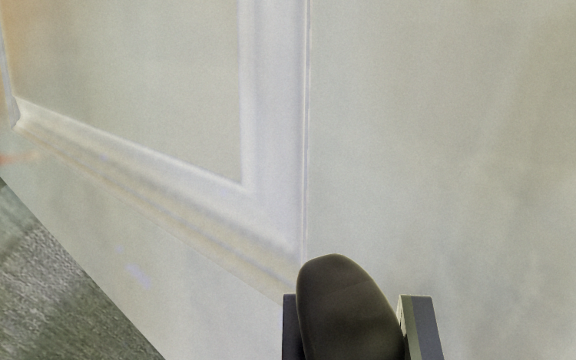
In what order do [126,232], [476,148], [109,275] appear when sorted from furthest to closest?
[109,275]
[126,232]
[476,148]

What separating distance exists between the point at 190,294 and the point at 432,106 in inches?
7.97

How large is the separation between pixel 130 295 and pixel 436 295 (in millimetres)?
297

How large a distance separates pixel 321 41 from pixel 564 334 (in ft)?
0.375

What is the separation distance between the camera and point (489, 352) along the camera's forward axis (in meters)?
0.133

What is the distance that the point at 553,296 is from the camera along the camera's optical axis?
0.384 feet

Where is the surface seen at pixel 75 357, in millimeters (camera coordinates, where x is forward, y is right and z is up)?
(1011, -424, -357)

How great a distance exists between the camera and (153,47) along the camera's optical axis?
28.3 cm

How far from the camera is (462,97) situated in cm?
13.1

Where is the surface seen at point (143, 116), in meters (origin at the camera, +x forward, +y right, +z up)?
(0.310, -0.085, 0.037)

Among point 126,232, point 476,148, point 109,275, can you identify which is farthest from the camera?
point 109,275

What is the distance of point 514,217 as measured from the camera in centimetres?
12.3

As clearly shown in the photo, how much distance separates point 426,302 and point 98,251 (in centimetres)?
38.2

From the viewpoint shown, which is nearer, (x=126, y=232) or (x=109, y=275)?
(x=126, y=232)

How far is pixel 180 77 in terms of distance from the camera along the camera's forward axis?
263 millimetres

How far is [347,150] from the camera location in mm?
169

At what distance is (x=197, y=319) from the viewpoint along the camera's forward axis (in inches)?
11.47

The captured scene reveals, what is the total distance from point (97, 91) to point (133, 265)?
0.125m

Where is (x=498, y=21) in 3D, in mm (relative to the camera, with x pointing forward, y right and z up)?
(121, 50, 37)

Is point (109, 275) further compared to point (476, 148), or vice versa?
point (109, 275)

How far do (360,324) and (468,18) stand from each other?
0.080 m

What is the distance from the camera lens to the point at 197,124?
255 mm
